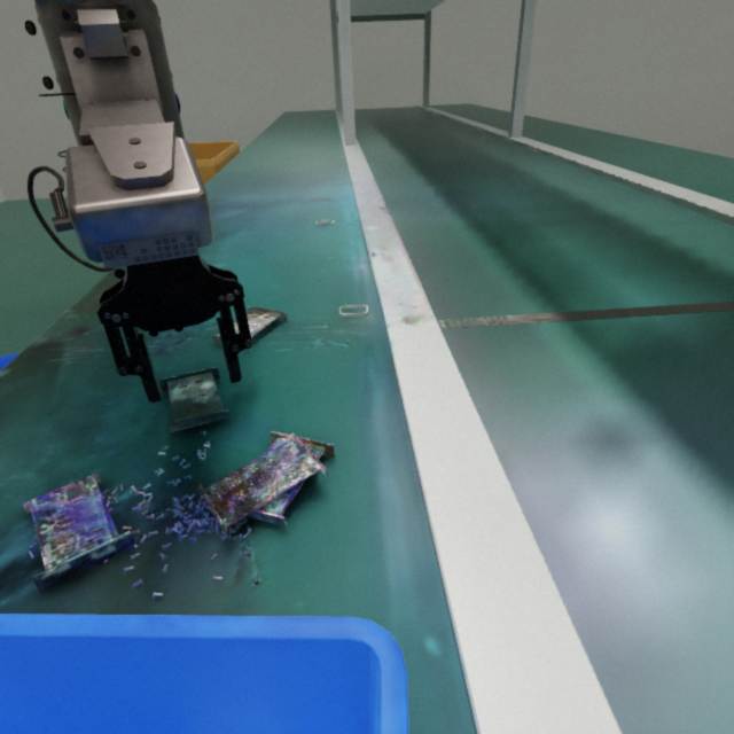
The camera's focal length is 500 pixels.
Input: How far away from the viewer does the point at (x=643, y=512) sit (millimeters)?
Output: Approx. 278 millimeters
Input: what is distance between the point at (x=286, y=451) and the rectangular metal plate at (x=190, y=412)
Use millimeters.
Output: Approx. 97 millimeters
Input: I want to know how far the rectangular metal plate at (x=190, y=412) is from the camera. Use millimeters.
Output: Approx. 355 millimeters
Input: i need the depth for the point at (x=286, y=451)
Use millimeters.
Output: Approx. 299 millimeters
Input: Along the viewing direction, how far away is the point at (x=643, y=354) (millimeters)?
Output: Approx. 426 millimeters
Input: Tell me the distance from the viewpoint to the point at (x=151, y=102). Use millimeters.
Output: Approx. 234 millimeters
